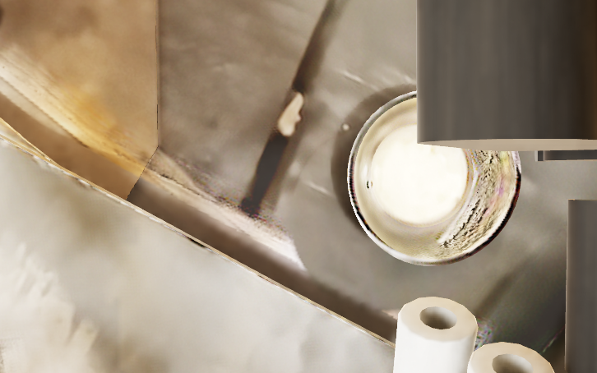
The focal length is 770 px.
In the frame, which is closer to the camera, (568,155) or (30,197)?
(568,155)

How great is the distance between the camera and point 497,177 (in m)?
0.459

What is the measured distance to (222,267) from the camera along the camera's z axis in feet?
1.236

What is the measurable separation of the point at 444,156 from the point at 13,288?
0.836 feet

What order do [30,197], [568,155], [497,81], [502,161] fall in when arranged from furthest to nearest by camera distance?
[502,161], [30,197], [568,155], [497,81]

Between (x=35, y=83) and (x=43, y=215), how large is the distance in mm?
121

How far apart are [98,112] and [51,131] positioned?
29 millimetres

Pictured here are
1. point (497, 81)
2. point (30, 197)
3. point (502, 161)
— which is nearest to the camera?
point (497, 81)

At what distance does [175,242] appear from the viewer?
37.5 cm

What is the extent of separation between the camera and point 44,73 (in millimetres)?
461

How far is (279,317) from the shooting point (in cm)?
37.9

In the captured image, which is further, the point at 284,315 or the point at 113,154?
the point at 113,154

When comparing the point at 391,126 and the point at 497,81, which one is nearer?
the point at 497,81

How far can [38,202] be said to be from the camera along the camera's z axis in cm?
37.1

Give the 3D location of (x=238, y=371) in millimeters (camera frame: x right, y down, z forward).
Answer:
(-29, 90, 380)

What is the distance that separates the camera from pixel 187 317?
377 millimetres

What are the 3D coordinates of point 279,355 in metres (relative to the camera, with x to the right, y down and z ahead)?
(-0.009, 0.083, 0.380)

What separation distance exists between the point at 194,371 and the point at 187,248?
0.060 metres

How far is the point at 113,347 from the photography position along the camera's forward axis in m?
0.376

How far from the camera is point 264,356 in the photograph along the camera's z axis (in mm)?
380

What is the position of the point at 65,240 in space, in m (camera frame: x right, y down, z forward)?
(-0.110, 0.025, 0.372)

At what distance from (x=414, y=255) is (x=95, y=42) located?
0.226 metres

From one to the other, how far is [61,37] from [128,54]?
4.0 cm
